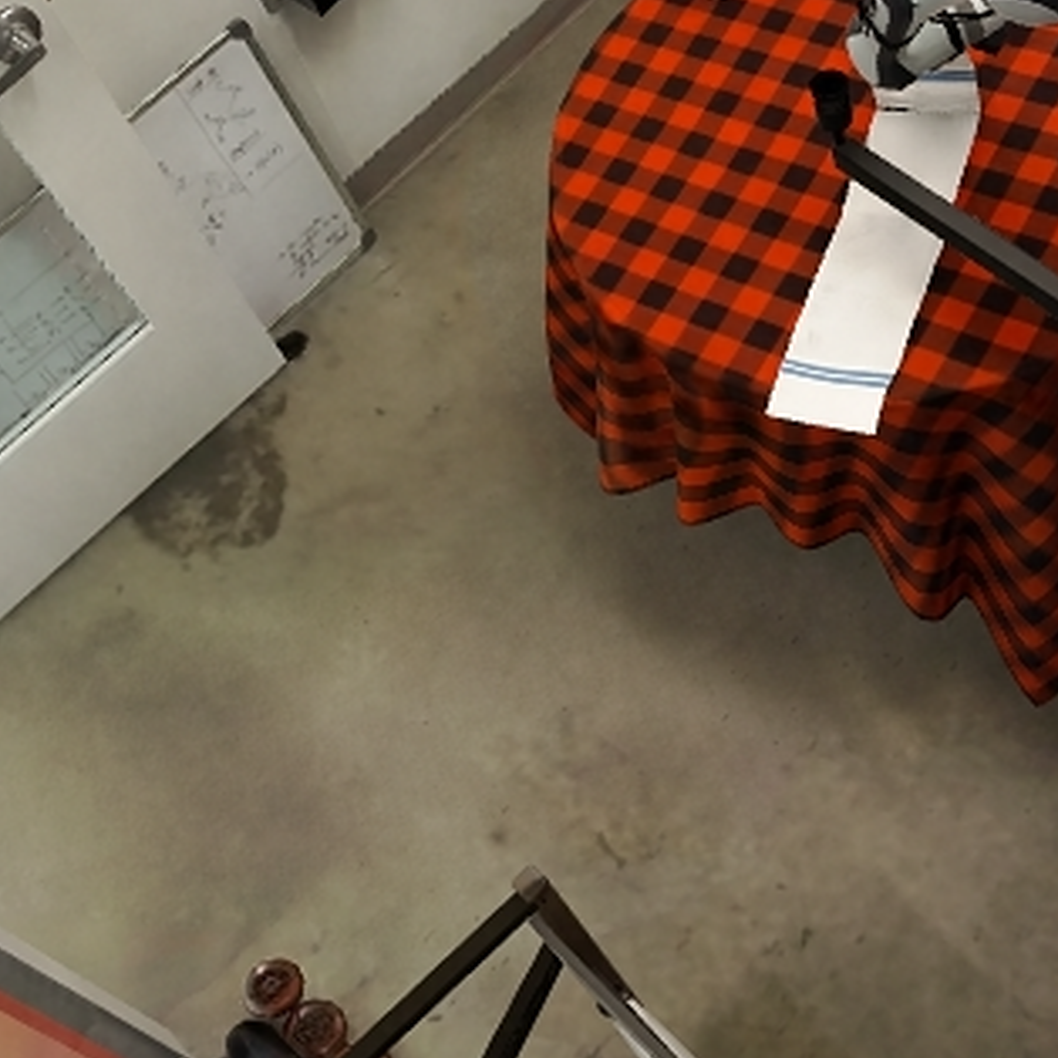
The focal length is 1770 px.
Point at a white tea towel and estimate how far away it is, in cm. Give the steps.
Pixel: (881, 267)
Edge pixels: (808, 297), (909, 334)
Size in pixels = sqrt((909 - 808)**2 + (334 - 297)**2) = 108 px
Real size ~ 13.8 cm
Depth = focal length * real size / size in pixels = 1770 * 13.8 / 108 = 226.2 cm
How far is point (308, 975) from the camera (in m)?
2.787
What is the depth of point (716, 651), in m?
2.867
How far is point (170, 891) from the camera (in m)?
2.940
